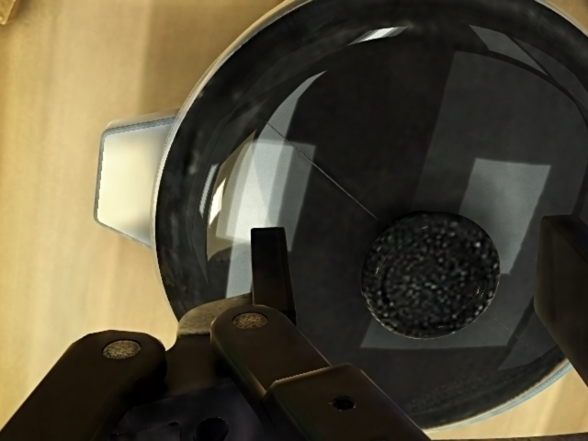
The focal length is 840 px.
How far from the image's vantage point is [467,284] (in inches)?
7.09

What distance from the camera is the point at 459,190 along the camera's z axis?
7.38 inches

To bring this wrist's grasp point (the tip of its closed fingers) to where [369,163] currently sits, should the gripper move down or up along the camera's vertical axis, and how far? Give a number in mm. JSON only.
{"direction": "up", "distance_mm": 21}

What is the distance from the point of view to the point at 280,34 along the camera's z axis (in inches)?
6.99

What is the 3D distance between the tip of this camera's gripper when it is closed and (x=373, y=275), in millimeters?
8

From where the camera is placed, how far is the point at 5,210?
0.885ft

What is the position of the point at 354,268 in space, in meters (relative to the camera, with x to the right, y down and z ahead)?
(0.014, 0.011, 0.193)

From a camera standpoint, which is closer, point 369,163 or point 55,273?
point 369,163

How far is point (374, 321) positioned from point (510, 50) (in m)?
0.069

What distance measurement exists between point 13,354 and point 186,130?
143mm

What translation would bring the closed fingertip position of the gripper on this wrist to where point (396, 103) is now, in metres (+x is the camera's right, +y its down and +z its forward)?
(-0.002, -0.033, 0.005)

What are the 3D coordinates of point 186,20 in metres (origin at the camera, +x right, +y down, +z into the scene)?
(-0.032, -0.060, 0.250)

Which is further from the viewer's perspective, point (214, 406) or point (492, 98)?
point (492, 98)

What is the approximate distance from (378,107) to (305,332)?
0.057m

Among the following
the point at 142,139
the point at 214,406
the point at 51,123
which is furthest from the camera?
the point at 51,123

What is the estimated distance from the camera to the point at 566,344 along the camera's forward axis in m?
0.157

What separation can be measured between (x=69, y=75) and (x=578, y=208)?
0.503ft

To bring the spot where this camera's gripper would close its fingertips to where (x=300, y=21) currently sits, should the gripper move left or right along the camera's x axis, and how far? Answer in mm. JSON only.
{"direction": "left", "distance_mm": 22}

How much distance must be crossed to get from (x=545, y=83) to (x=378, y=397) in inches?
4.23

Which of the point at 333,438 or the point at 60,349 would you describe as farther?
the point at 60,349

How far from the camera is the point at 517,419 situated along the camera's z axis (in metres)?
0.306

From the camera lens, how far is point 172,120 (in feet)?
0.666

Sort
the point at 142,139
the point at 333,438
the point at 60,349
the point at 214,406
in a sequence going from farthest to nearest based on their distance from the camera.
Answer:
the point at 60,349, the point at 142,139, the point at 214,406, the point at 333,438

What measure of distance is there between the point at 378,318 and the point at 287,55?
0.060m

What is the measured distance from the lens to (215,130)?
0.181 metres

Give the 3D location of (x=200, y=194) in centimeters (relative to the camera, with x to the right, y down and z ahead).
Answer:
(-2.1, -0.6, 18.5)

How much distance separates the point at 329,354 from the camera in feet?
0.664
